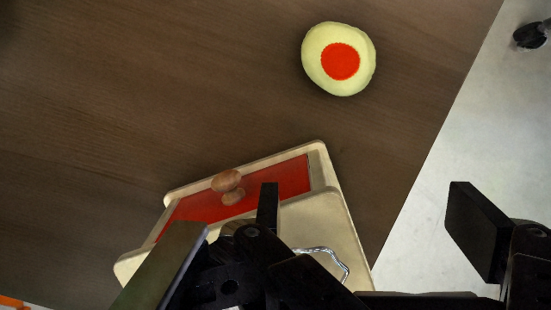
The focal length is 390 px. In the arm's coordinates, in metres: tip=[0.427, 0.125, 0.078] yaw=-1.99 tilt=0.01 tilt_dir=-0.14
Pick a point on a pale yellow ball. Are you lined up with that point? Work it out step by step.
Pale yellow ball: at (336, 66)
Going straight down, the gripper lands at: (326, 113)
Error right in the picture ≈ 0.003 m
Error up in the picture ≈ 0.042 m
Picture right, in the arm's axes = (cos(yaw), sin(yaw)) = (cos(-1.99), sin(-1.99)) = (-0.407, -0.913)
Picture up, in the arm's axes = (-sin(yaw), cos(yaw)) = (0.913, -0.407)
Move = error right × picture right + error up × picture up = 0.003 × (-0.407, -0.913) + 0.042 × (0.913, -0.407) = (0.037, -0.020) m
Goal = tip + move = (0.427, 0.125) + (0.037, -0.020) = (0.464, 0.105) m
Distance to move = √(0.037² + (-0.020)²) = 0.042 m
Lined up (within 0.02 m)? 0.042 ≥ 0.02, so no
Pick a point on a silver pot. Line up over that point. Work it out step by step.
Silver pot: at (342, 281)
Going straight down, the gripper lands at: (326, 113)
Error right in the picture ≈ -0.003 m
Error up in the picture ≈ -0.060 m
Picture right, in the arm's axes = (cos(yaw), sin(yaw)) = (cos(-1.99), sin(-1.99)) = (-0.407, -0.913)
Picture up, in the arm's axes = (-sin(yaw), cos(yaw)) = (0.913, -0.407)
Move = error right × picture right + error up × picture up = -0.003 × (-0.407, -0.913) + (-0.060) × (0.913, -0.407) = (-0.054, 0.027) m
Goal = tip + move = (0.427, 0.125) + (-0.054, 0.027) = (0.373, 0.152) m
Distance to move = √((-0.054)² + 0.027²) = 0.060 m
Already lined up (within 0.02 m)? 0.060 ≥ 0.02, so no
